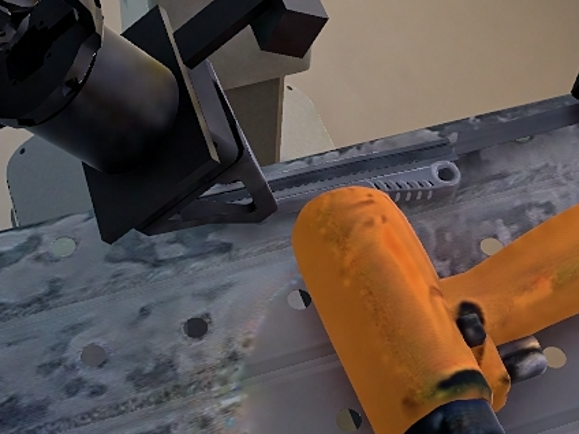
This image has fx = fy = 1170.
Q1. How far are the spot at pixel 484,403 and the orange cordless drill at pixel 381,335 from each other?
Options: 8.5 centimeters | 13.8 centimeters | 5.3 centimeters | 22.4 centimeters
A1. 5.3 centimeters

Q2. which one closer to camera, the orange cordless drill at pixel 381,335 or the dark grey knife blade at pixel 515,131?
Options: the orange cordless drill | the dark grey knife blade
A2. the orange cordless drill

Q3. Can you tell if the spot at pixel 268,142 is closer to the camera than the spot at pixel 526,249?
Options: Yes | No
A3. No

Q4. depth of the spot at pixel 262,157
Options: 28.1 centimeters | 80.8 centimeters | 137.1 centimeters | 47.6 centimeters
A4. 137.1 centimeters

Q5. Depth check: is the spot at pixel 137,36 in front of the spot at pixel 504,134 from the camera's point of view?
Options: Yes | No
A5. Yes

